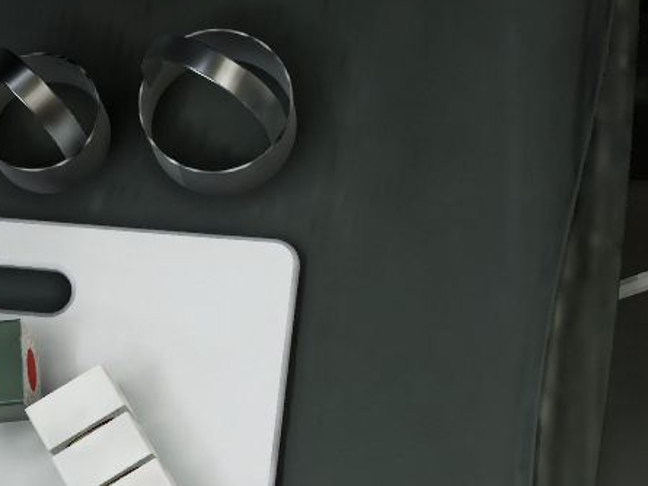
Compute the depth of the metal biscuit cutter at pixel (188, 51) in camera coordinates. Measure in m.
Approximately 0.704 m

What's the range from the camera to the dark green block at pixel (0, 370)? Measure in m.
Approximately 0.705 m

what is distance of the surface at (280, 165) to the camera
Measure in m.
Approximately 0.769 m

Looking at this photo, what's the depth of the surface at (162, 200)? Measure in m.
Approximately 0.771 m

